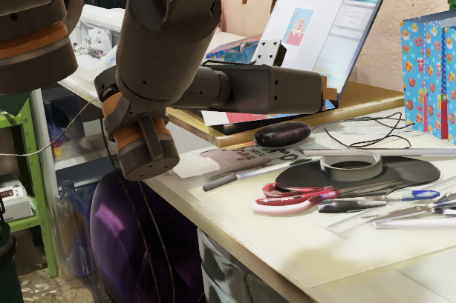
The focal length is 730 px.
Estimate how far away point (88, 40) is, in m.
1.974
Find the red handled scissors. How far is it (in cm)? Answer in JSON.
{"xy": [266, 205], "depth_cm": 98.7}
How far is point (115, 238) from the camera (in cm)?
205.7
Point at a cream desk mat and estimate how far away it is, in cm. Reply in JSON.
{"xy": [293, 244], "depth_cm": 89.5}
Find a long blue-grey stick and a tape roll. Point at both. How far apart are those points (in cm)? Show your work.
Long blue-grey stick: pixel (266, 170), depth ~ 112.7 cm
Tape roll: pixel (374, 160), depth ~ 109.9 cm
Offset in the image plane ~ 16.0 cm
Depth offset = 112.7 - 109.9 = 2.8 cm
Total distance = sqrt(offset in the image plane**2 + depth offset**2) = sqrt(16.0**2 + 2.8**2) = 16.2 cm
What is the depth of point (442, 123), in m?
1.179
